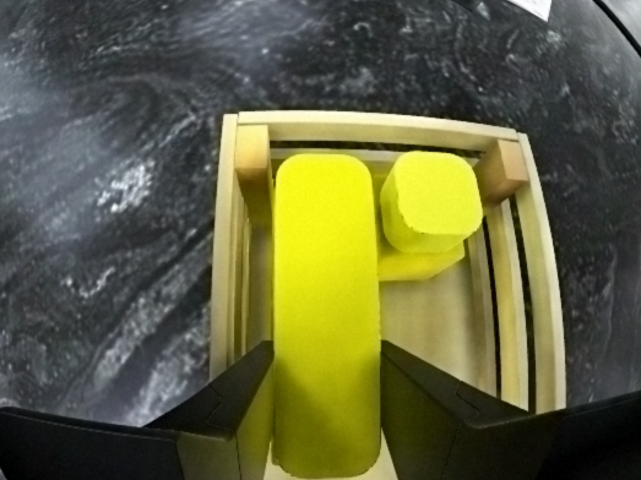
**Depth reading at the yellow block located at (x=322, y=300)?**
The depth of the yellow block located at (x=322, y=300) is 98 millimetres.

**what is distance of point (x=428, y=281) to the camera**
The depth of point (x=428, y=281) is 163 millimetres.

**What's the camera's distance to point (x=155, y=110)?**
Judging by eye, point (x=155, y=110) is 185 millimetres from the camera.

